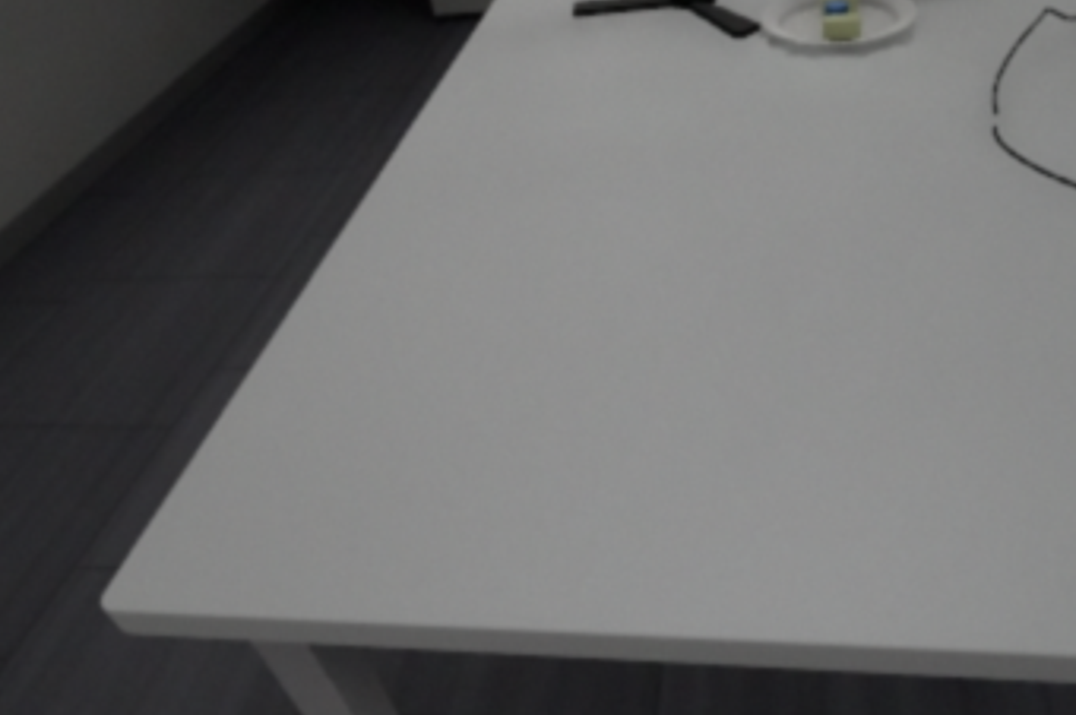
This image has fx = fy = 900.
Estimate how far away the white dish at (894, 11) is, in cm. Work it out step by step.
Actual span: about 17.3 cm
Edges: (759, 17), (916, 17)
Span in pixels = 916 - 759 = 157 px
Distance = focal length * actual span / span in pixels = 900 * 17.3 / 157 = 99.2 cm
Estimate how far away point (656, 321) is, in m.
0.65
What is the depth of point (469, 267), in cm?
73.3
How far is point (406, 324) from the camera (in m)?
0.68
